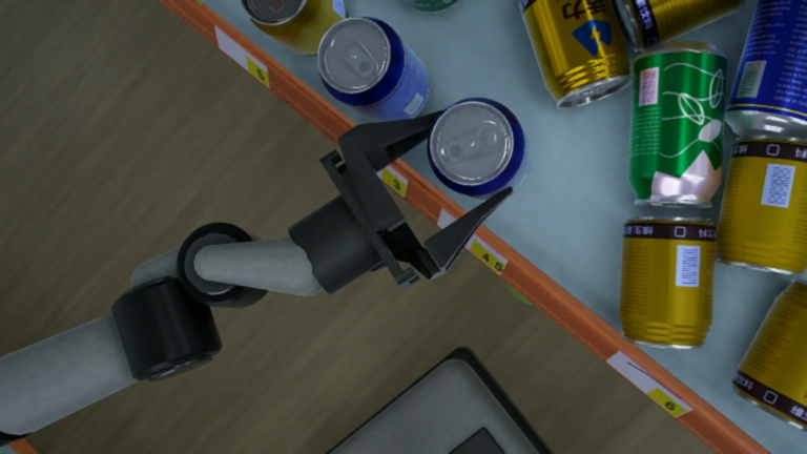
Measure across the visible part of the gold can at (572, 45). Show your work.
Real span: about 6.4 cm
Edges: (536, 58), (620, 30)
Span in the image = sqrt((620 - 536)^2 + (58 - 30)^2) = 89 px
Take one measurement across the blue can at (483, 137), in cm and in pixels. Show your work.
Real span: about 6.5 cm
Edges: (466, 195), (495, 101)
Span in the image = sqrt((495 - 466)^2 + (195 - 101)^2) = 98 px
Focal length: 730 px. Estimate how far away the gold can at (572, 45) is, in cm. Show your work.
Depth = focal length * real span / span in the image = 730 * 6.4 / 89 = 52.5 cm
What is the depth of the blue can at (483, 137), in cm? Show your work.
Depth = focal length * real span / span in the image = 730 * 6.5 / 98 = 48.4 cm
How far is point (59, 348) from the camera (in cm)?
51.4
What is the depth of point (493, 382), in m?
1.464
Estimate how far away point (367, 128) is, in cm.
49.2
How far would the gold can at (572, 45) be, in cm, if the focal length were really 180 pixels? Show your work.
Depth = focal length * real span / span in the image = 180 * 6.4 / 89 = 12.9 cm
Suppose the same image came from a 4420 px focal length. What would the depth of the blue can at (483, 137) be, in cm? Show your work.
Depth = focal length * real span / span in the image = 4420 * 6.5 / 98 = 293.2 cm
